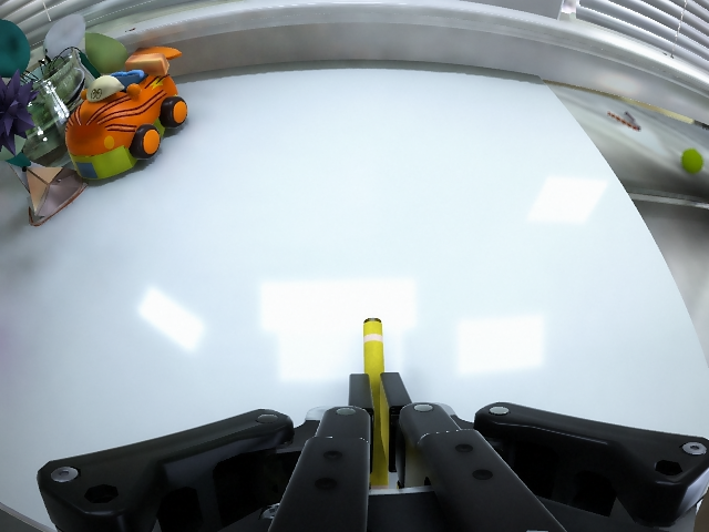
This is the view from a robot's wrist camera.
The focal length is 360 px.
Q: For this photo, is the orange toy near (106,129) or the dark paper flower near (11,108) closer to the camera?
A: the dark paper flower
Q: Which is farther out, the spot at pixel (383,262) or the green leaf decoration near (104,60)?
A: the green leaf decoration near (104,60)
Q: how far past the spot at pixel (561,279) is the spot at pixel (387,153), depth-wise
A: about 6.1cm
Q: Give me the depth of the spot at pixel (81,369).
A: about 15.4cm
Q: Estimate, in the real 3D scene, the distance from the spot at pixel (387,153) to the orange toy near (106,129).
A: about 21.6cm
